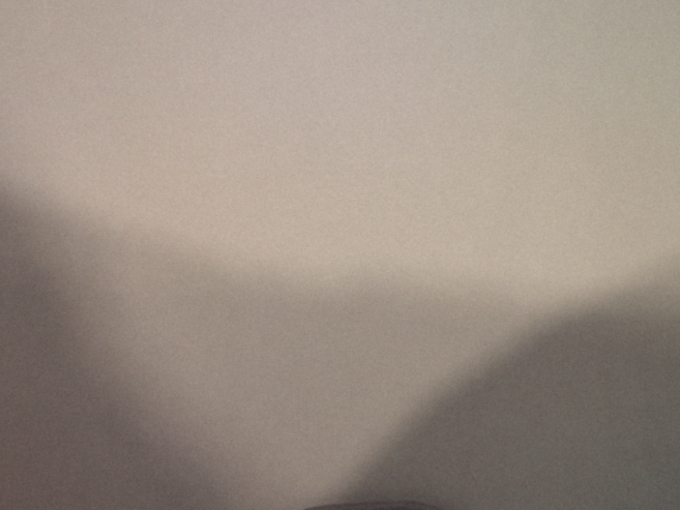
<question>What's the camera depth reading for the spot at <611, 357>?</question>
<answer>Approximately 4.7 cm</answer>
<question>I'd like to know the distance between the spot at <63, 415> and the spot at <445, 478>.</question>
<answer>Approximately 2.3 cm</answer>
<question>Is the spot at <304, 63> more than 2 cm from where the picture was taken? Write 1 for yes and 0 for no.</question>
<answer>1</answer>
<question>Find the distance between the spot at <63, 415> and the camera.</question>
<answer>Approximately 4.6 cm</answer>
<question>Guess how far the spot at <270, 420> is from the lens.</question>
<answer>Approximately 4.6 cm</answer>
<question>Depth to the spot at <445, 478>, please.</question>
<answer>Approximately 4.6 cm</answer>
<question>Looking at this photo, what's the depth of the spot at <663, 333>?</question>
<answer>Approximately 4.7 cm</answer>
